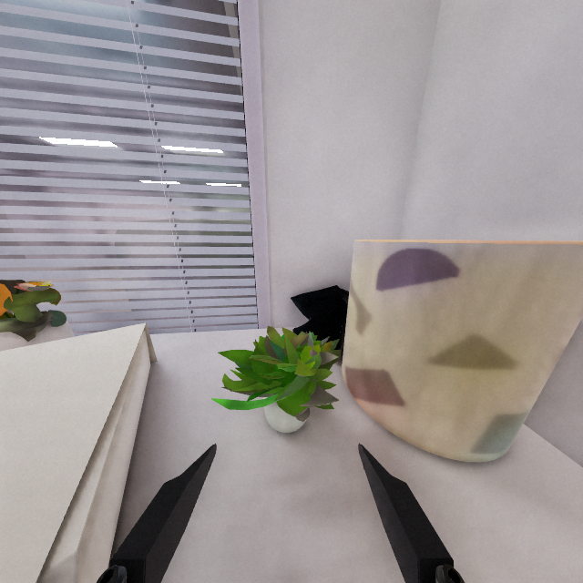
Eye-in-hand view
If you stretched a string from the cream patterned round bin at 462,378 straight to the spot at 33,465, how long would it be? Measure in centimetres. 28.3 centimetres
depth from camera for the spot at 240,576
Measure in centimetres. 10.1 centimetres
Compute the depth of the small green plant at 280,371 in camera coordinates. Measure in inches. 6.4 inches
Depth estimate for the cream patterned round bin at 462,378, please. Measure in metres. 0.131 metres
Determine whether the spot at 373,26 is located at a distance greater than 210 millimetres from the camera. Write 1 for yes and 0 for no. 1
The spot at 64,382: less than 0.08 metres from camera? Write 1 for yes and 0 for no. 0
